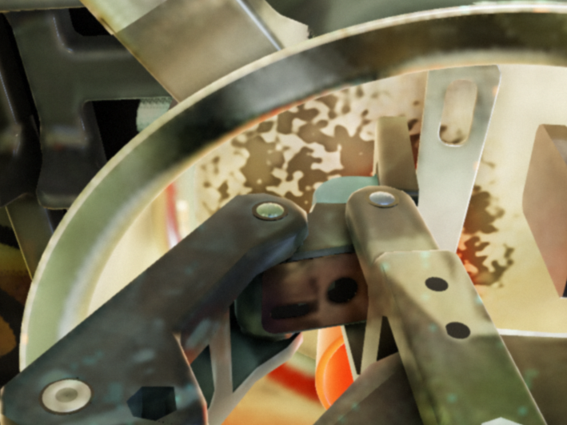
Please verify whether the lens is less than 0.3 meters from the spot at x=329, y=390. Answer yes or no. yes
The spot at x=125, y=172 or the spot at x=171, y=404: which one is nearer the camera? the spot at x=171, y=404
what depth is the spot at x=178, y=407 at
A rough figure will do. 0.08 meters
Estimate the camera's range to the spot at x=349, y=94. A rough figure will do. 0.20 meters
